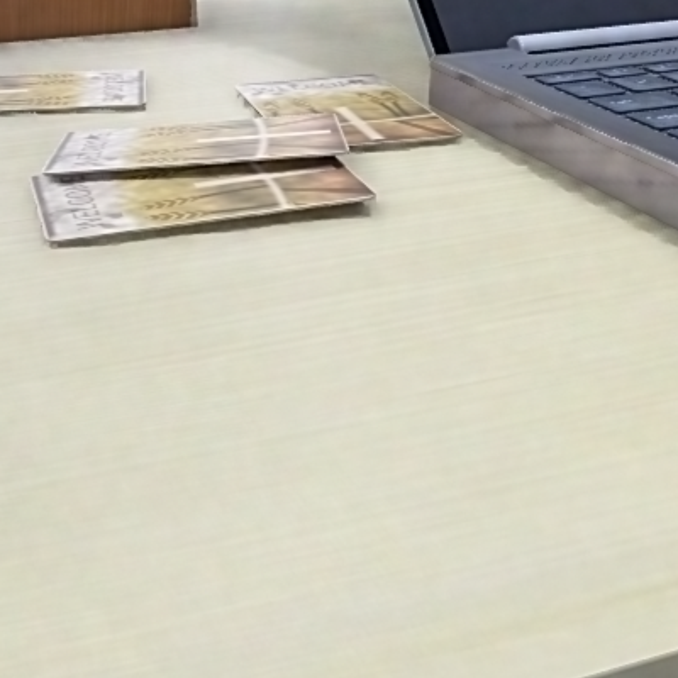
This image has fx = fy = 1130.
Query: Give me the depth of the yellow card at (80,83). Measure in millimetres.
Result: 414 millimetres
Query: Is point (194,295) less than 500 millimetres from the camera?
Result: Yes
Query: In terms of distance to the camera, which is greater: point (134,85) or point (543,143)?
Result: Point (134,85)
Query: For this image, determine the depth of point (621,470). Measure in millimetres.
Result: 187 millimetres
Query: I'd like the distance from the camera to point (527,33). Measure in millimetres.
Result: 404 millimetres
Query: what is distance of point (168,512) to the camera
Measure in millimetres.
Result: 172 millimetres
